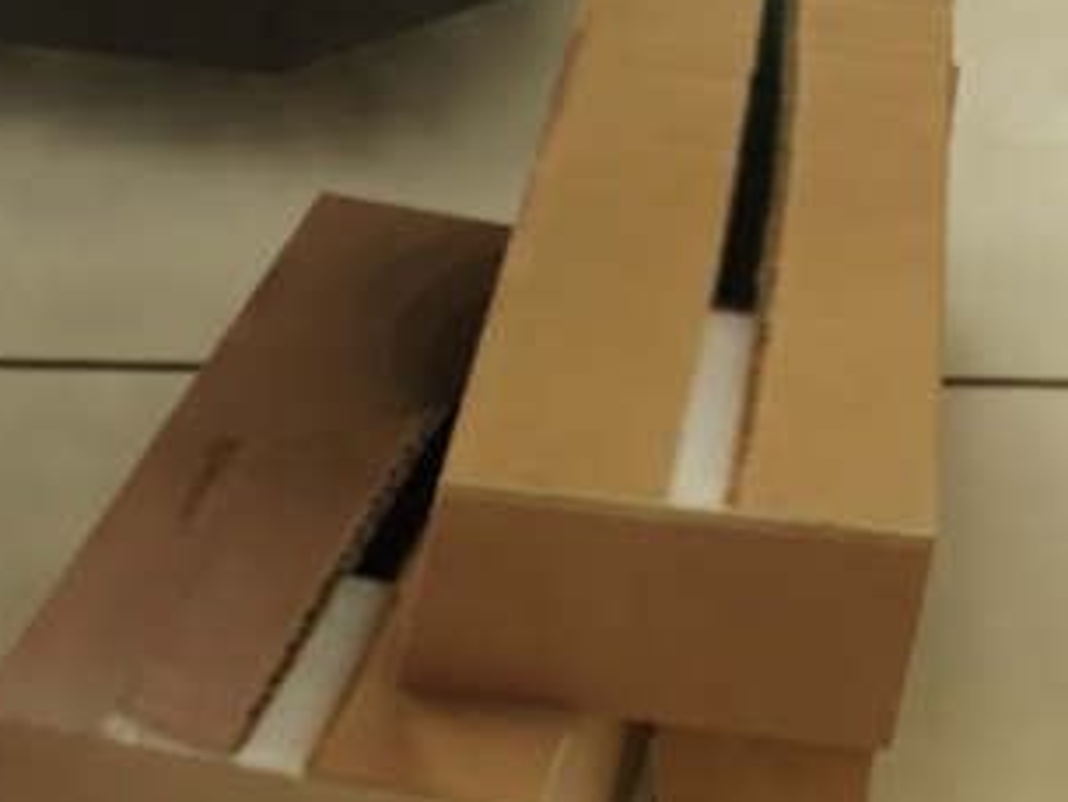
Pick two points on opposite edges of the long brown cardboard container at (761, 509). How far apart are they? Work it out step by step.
Real span ~ 8.4 cm
Edge pixels: (515, 226), (945, 319)
Span in the image = sqrt((945 - 515)**2 + (319 - 226)**2) = 440 px
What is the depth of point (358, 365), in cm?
46.5
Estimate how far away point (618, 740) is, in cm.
44.0
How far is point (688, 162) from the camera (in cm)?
42.9
